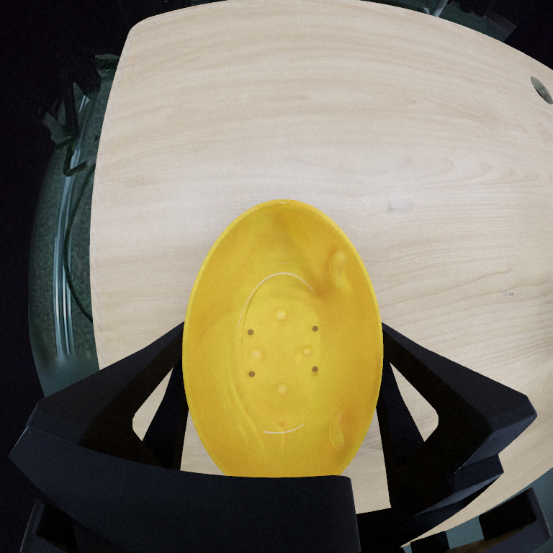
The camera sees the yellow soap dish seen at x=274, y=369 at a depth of 5.1 in.
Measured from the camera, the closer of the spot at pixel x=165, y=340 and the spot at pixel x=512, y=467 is the spot at pixel x=165, y=340.
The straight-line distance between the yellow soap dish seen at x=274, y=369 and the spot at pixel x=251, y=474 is 2.1 in.
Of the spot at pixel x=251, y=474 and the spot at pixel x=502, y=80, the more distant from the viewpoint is the spot at pixel x=502, y=80.
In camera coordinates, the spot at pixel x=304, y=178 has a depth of 7.1 in.
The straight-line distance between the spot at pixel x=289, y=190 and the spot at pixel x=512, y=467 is 13.9 in.
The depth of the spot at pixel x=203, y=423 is 3.9 in.
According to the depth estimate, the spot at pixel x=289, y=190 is 7.1 in from the camera.
